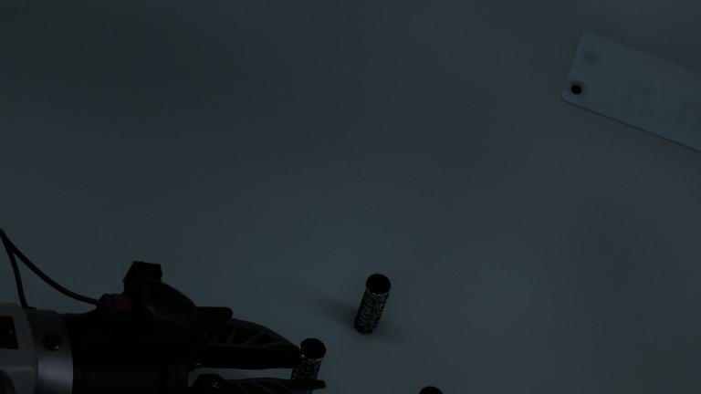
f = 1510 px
Q: Please identify which of pixel <392, 147> and the metal pin seen at <313, 355> is nearest the camera.
A: metal pin seen at <313, 355>
Q: Measure the metal spring seen at <366, 332> to the metal pin seen at <313, 355>, straight line. Give it in cm. Just the number.
A: 11.7
Q: Tell me if pixel <495, 345> is nearer to the camera than 70 centimetres. Return a boolean.
A: false
Q: I'd like the distance from the camera to the metal spring seen at <366, 332>. Give it in cm. Just the number.
A: 101.3
Q: From pixel <525, 378>, how far is pixel <453, 261> in cm? Just the number.
A: 9.8
Q: Work out how far pixel <472, 316> is from the camera's viewpoint. Give it in cm. Just the number.
A: 103.6
Q: Given 50 centimetres, is pixel <279, 198> nearer the camera than that? Return a boolean.
A: false
Q: In this picture, how far from the camera is pixel <189, 274> in cm? Just the number.
A: 102.0
